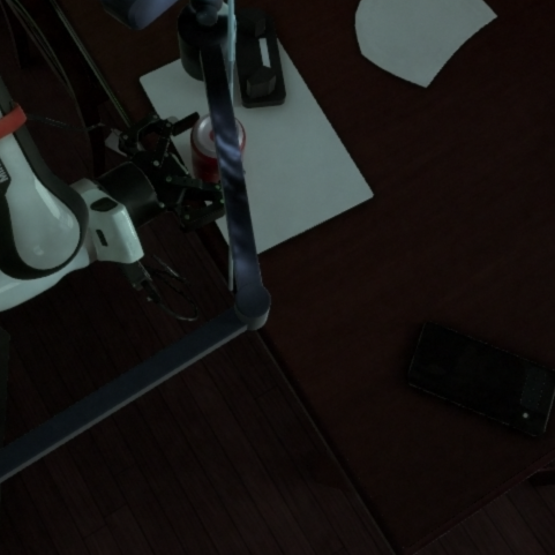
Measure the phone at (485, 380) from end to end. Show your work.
Physical size: about 16.5 cm
Endpoints: (415, 352), (551, 406)
Apparent size = sqrt((551 - 415)^2 + (406 - 352)^2) = 146 px
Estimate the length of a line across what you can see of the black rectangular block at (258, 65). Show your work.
Physical size: about 13.5 cm
Endpoints: (250, 8), (264, 107)
Apparent size = sqrt((264 - 250)^2 + (107 - 8)^2) = 100 px
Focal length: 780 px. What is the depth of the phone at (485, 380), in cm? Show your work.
Distance = focal length * physical size / apparent size = 780 * 16.5 / 146 = 88.2 cm
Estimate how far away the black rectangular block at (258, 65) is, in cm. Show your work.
Distance = focal length * physical size / apparent size = 780 * 13.5 / 100 = 105.3 cm
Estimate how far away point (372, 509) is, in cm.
90.1
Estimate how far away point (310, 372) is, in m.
0.949
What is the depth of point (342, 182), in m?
1.016
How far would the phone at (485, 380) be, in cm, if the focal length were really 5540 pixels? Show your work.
Distance = focal length * physical size / apparent size = 5540 * 16.5 / 146 = 626.1 cm
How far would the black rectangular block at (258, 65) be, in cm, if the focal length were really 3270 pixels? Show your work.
Distance = focal length * physical size / apparent size = 3270 * 13.5 / 100 = 441.4 cm
